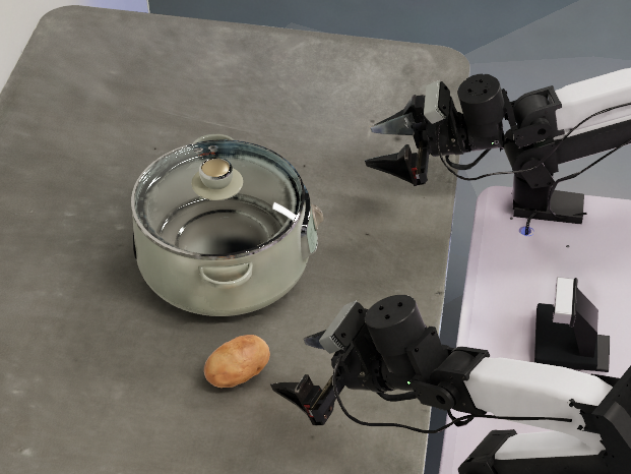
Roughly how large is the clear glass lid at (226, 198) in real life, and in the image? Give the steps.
Physical size ≈ 23.7 cm
Opposite edges: (131, 198), (304, 198)
Size in the image = 304 − 131 = 173 px
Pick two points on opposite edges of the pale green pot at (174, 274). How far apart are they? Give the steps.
Physical size ≈ 25.0 cm
Opposite edges: (140, 271), (317, 242)
Size in the image = √((317 − 140)² + (271 − 242)²) = 179 px
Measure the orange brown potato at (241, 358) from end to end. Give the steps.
Physical size ≈ 9.3 cm
Opposite edges: (205, 377), (268, 346)
Size in the image = √((268 − 205)² + (377 − 346)²) = 70 px
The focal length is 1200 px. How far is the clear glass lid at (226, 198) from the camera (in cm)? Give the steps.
Depth = focal length × physical size / size in the image = 1200 × 23.7 / 173 = 164.4 cm
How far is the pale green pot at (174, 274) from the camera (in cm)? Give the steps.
Depth = focal length × physical size / size in the image = 1200 × 25.0 / 179 = 167.6 cm
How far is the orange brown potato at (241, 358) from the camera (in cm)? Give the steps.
Depth = focal length × physical size / size in the image = 1200 × 9.3 / 70 = 159.4 cm
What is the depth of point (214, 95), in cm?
203.4
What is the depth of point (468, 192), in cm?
303.1
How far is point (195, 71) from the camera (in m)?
2.071
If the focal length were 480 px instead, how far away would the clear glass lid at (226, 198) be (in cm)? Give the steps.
Depth = focal length × physical size / size in the image = 480 × 23.7 / 173 = 65.8 cm
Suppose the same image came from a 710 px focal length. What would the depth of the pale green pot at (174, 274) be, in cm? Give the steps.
Depth = focal length × physical size / size in the image = 710 × 25.0 / 179 = 99.2 cm
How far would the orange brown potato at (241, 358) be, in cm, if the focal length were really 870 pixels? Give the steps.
Depth = focal length × physical size / size in the image = 870 × 9.3 / 70 = 115.6 cm
